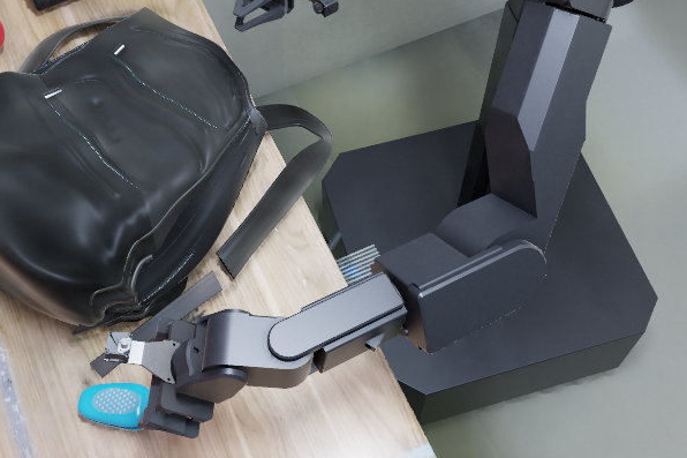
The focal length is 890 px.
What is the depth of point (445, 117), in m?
2.460
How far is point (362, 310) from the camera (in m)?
0.932
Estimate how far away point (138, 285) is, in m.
1.157
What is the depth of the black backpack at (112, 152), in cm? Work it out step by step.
True span: about 44.2 cm
Edge pixels: (8, 295), (198, 34)
Apparent span = sqrt((198 - 8)^2 + (295 - 34)^2) = 323 px
Distance from the camera = focal length * true span / apparent span = 890 * 44.2 / 323 = 121.8 cm
